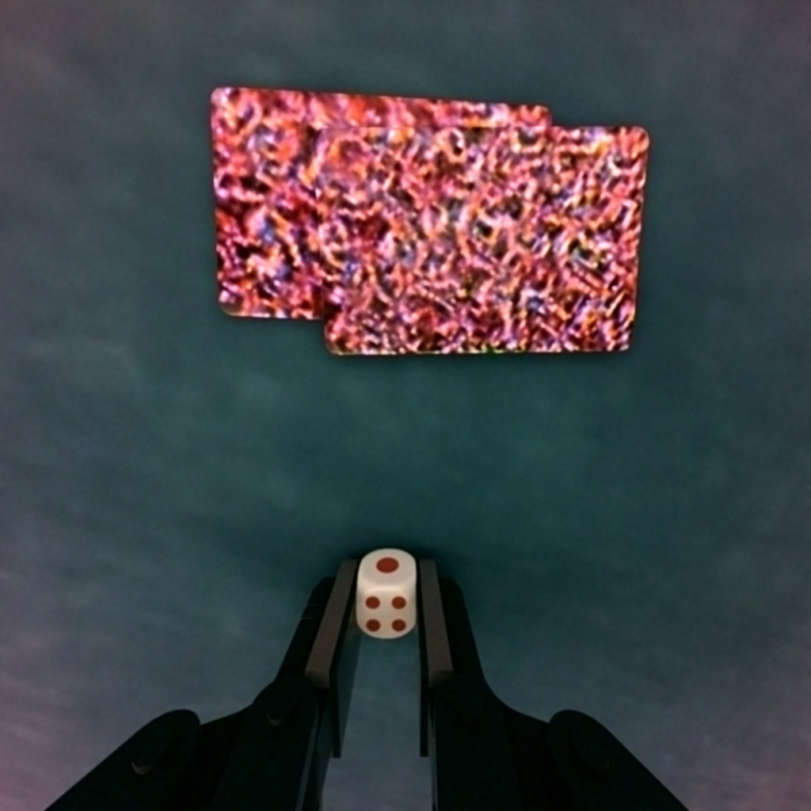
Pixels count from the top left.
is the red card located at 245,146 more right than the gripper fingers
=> no
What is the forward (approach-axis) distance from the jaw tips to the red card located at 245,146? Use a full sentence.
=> The red card located at 245,146 lies ahead of the gripper tips, along the gripper axis, by 0.5 cm.
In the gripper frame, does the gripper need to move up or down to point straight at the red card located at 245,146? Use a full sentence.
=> In the end effector's frame, the vertical direction toward the red card located at 245,146 is up.
